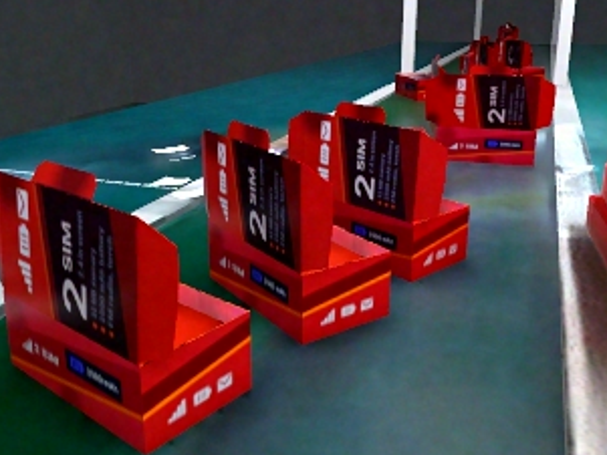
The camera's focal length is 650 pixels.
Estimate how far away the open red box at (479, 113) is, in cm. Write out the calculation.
Actual span ≈ 18.0 cm
Edges: (425, 110), (552, 118)
Span in the image = √((552 − 425)² + (118 − 110)²) = 127 px
Depth = focal length × actual span ÷ span in the image = 650 × 18.0 ÷ 127 = 92.1 cm
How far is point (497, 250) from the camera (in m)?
0.626
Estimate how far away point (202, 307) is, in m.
0.412
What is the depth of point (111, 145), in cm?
104.8
